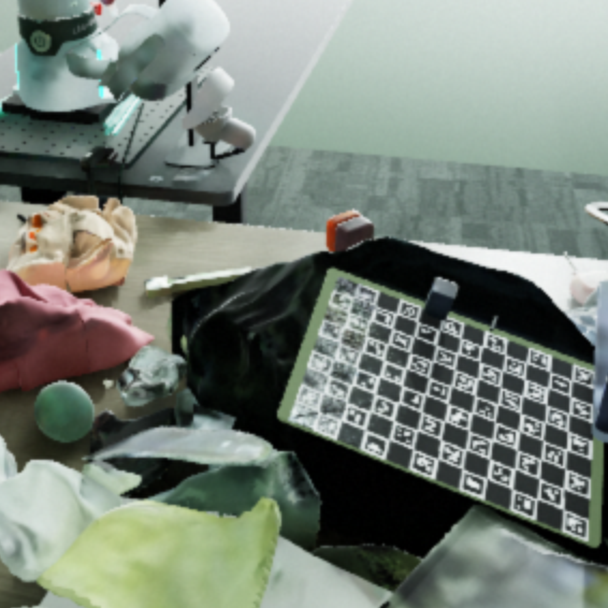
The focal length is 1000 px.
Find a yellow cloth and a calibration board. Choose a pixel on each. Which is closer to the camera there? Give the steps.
Yellow cloth: pixel (136, 566), depth ≈ 75.7 cm
Calibration board: pixel (538, 413), depth ≈ 84.8 cm
Depths: 75.7 < 84.8
Closer to the camera: yellow cloth
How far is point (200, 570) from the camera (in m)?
0.740
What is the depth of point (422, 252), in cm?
96.1
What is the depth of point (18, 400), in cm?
105.4
